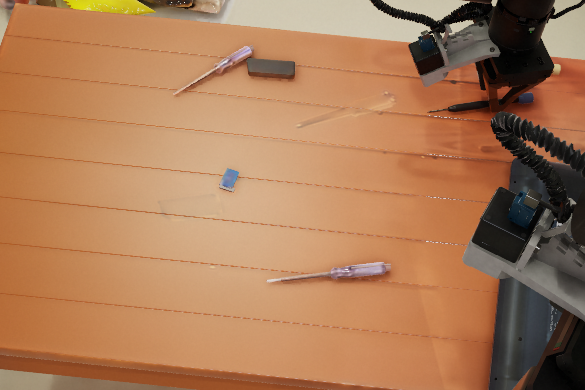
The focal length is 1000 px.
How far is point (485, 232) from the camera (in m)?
0.57
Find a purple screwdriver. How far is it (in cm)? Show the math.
Location: (371, 271)
Edge pixels: (266, 281), (390, 266)
Size in pixels = √((390 − 266)² + (281 − 266)²) = 125 px
Real size ≈ 13.1 cm
Distance = focal length × real size / size in pixels = 1000 × 13.1 / 125 = 104.8 cm
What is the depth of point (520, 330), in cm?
100.1
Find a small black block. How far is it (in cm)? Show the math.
Location: (261, 70)
Edge pixels: (247, 66), (294, 70)
Size in pixels = √((294 − 247)² + (70 − 66)²) = 47 px
Real size ≈ 5.7 cm
Distance = focal length × real size / size in pixels = 1000 × 5.7 / 47 = 121.3 cm
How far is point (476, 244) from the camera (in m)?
0.58
